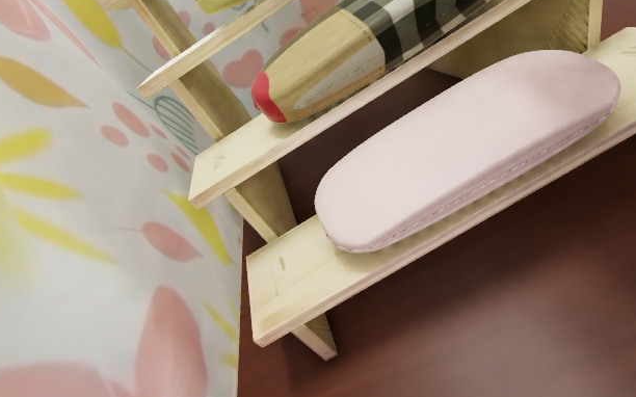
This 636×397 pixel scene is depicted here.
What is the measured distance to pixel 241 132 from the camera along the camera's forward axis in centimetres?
22.6

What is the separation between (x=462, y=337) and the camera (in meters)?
0.166

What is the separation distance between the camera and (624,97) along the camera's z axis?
0.521 feet

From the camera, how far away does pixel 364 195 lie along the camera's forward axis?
0.154 meters

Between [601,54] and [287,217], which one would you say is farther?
[287,217]

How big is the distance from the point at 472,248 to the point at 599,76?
111 millimetres

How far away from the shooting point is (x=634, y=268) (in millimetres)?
151

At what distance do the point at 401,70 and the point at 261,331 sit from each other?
0.548 feet

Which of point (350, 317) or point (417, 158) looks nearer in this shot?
point (417, 158)

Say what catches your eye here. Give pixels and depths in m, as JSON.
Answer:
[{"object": "plaid glasses case", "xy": [402, 18], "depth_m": 0.153}, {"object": "pink glasses case", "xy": [380, 174], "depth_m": 0.154}]

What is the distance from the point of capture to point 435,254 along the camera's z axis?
0.685ft

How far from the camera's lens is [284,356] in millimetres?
210

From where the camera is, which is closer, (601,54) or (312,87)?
(312,87)

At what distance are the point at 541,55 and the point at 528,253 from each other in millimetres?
110

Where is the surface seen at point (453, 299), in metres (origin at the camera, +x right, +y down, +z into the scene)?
(0.081, 0.061, 0.182)

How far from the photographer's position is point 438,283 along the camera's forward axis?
19.4 centimetres

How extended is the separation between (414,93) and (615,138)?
0.824 feet

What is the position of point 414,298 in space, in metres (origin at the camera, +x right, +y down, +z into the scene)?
(0.061, 0.064, 0.194)
